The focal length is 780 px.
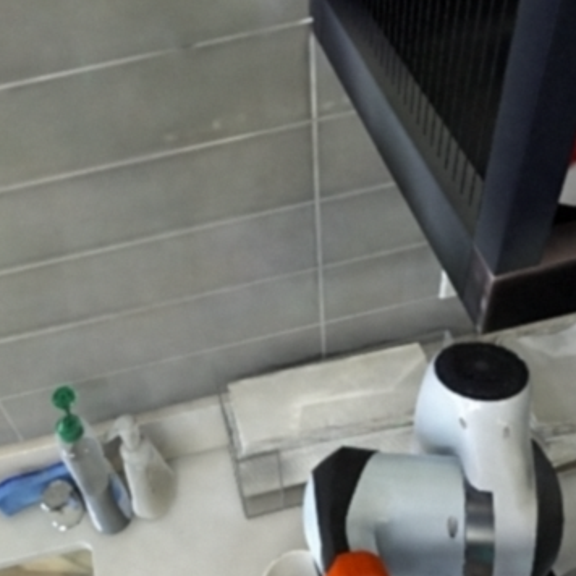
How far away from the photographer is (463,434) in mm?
573

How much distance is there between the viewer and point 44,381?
35.65 inches

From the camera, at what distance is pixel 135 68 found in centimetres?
63.7

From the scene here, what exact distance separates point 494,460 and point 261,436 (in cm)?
37.8

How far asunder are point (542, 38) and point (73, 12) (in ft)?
1.32

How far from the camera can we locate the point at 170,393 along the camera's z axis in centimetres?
99.0

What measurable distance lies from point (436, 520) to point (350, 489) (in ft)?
0.20

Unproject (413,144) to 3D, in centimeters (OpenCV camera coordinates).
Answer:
(7.4, -8.6, 47.4)

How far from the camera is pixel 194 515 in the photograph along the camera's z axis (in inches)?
40.07

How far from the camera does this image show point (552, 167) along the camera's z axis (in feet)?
1.16

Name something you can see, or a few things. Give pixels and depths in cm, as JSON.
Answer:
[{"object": "soap bottle", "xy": [101, 505], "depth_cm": 92.4}, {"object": "clear dispenser", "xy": [261, 470], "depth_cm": 92.9}]

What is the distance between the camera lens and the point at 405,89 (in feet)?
1.62

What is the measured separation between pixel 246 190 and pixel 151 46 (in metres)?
0.19

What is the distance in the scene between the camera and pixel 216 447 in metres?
1.08

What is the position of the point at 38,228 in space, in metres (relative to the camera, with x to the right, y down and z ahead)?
(-0.241, -0.057, 0.733)
